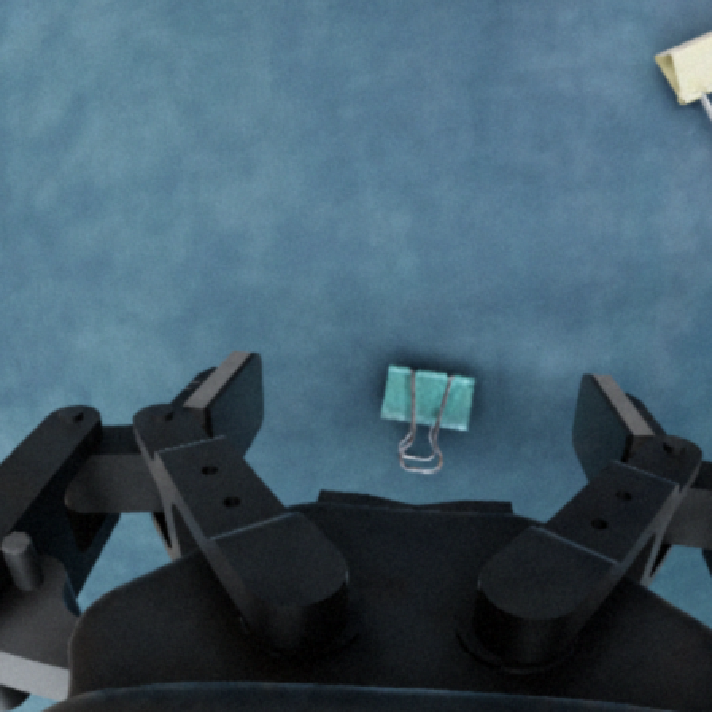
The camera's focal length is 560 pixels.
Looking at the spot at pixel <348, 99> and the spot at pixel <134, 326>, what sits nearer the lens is the spot at pixel <348, 99>.
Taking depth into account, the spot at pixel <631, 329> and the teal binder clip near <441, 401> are 77 mm apart.
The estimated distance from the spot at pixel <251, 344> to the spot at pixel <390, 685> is 171 mm.
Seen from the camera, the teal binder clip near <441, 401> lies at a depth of 199 mm.
